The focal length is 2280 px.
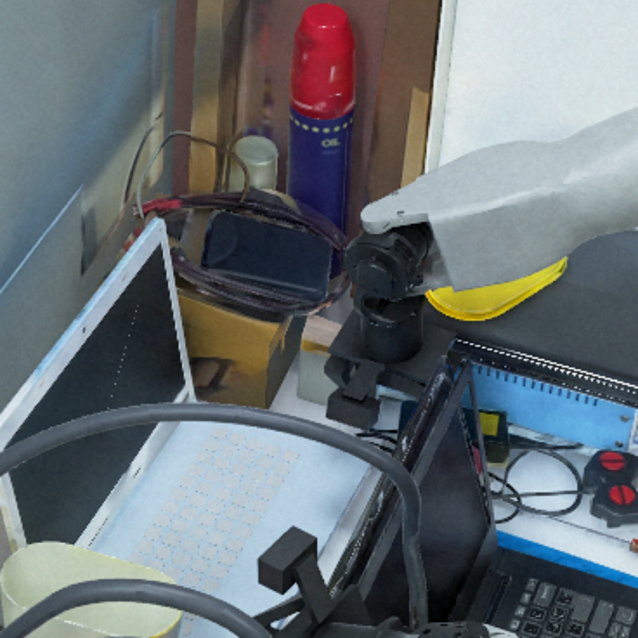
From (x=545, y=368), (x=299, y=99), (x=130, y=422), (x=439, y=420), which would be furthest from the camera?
(x=299, y=99)

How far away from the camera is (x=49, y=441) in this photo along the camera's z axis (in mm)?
1639

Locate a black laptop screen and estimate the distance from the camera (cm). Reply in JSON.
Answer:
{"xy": [458, 611], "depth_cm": 206.3}

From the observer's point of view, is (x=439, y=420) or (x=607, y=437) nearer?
(x=439, y=420)

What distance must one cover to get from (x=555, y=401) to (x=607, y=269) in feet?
0.46

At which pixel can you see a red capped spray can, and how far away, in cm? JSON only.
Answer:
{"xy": [332, 120], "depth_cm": 232.0}

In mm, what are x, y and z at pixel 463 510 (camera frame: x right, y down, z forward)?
(132, 175, 2075)

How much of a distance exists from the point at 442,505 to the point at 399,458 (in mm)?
109

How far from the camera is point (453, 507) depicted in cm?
205.0

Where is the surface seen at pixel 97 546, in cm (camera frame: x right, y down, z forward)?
(-20.7, 21.4, 213.7)

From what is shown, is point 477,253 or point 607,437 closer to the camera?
point 477,253

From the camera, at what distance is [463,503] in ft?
6.80

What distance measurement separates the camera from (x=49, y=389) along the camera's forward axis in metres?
2.01

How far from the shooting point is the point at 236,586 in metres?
2.11

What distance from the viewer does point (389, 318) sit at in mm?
2044

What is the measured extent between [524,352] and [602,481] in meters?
0.16

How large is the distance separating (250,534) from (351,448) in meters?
0.56

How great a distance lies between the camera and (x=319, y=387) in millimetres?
2306

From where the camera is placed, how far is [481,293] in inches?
87.36
